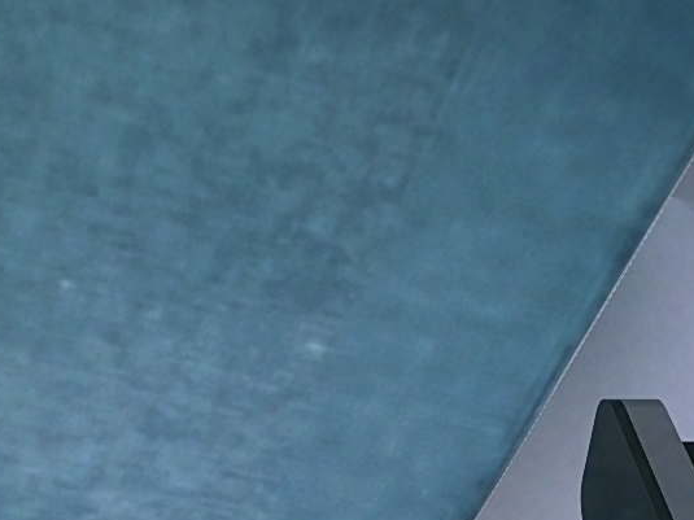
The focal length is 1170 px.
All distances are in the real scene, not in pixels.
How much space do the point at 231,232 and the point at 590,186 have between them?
10.0 centimetres

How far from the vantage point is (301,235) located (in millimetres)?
327

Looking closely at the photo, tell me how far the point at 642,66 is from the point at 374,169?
7.5 centimetres

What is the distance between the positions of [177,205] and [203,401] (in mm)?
69

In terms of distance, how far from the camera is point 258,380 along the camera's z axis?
0.352m

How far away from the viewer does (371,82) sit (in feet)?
0.999

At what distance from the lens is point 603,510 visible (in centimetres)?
15.5

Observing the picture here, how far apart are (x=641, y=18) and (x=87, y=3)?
5.56 inches

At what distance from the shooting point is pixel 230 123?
30.5cm

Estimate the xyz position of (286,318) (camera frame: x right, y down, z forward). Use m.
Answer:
(-0.018, 0.017, 0.341)

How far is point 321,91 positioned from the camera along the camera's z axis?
30.4 centimetres

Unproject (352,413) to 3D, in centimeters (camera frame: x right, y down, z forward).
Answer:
(0.1, 4.7, 36.4)

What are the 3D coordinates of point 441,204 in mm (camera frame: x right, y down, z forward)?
(26, -16, 328)

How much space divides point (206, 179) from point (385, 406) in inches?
3.83

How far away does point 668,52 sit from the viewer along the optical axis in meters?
0.313

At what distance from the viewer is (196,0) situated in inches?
11.23

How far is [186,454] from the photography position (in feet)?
1.193
